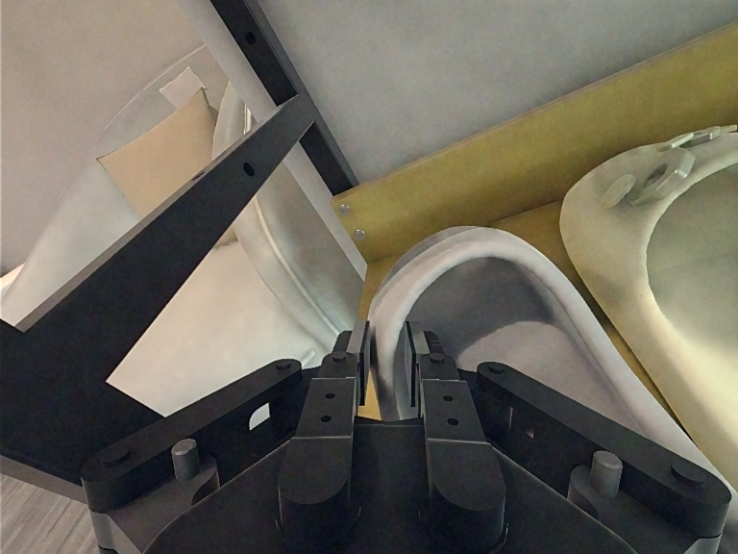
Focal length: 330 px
Pixel (200, 112) is farther from the camera than pixel (335, 392) by 676 millimeters.
Relative to the camera, pixel (402, 389) sits at a depth of 168 millimeters.
From the lens, pixel (331, 346) is about 552 millimeters away.
